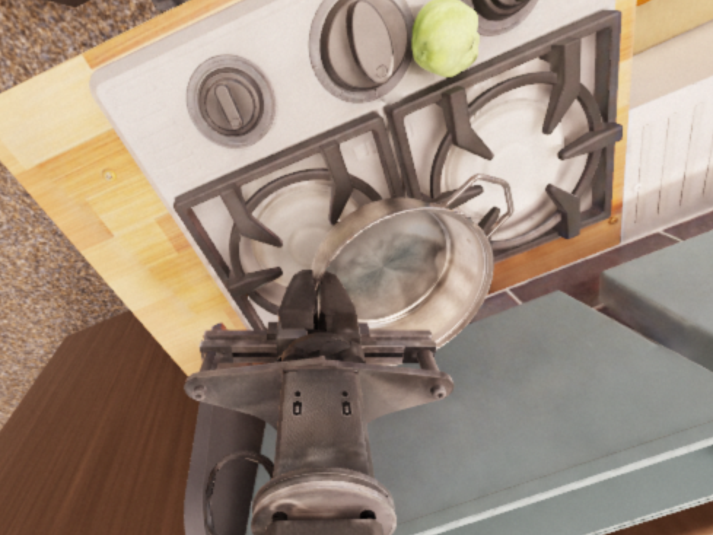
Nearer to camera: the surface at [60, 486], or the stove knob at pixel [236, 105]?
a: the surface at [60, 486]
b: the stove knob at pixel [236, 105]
b

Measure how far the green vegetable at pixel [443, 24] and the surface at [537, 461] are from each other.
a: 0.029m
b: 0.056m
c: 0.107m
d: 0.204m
d

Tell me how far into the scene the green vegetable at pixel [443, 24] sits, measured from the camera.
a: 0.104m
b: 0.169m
b

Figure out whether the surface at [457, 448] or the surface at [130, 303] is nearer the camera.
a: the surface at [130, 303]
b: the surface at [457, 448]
b

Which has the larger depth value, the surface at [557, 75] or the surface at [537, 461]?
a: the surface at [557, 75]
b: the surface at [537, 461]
a

